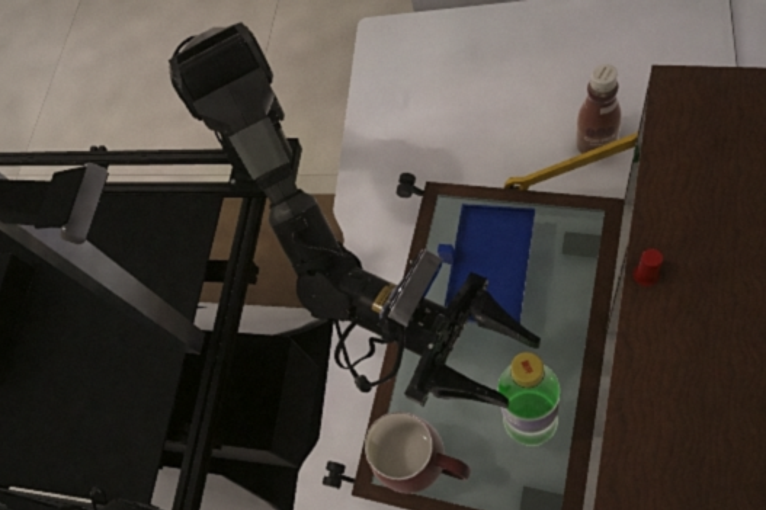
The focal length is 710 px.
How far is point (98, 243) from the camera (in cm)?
124.9
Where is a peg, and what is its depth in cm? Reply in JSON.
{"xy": [651, 269], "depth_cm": 60.7}
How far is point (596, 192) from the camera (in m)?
1.03
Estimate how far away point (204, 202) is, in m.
1.22
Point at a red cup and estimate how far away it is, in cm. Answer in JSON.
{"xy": [404, 459], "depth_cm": 89.7}
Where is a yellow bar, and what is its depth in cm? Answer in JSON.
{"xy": [605, 153], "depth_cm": 87.3}
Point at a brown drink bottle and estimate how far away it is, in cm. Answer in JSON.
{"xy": [602, 106], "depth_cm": 95.1}
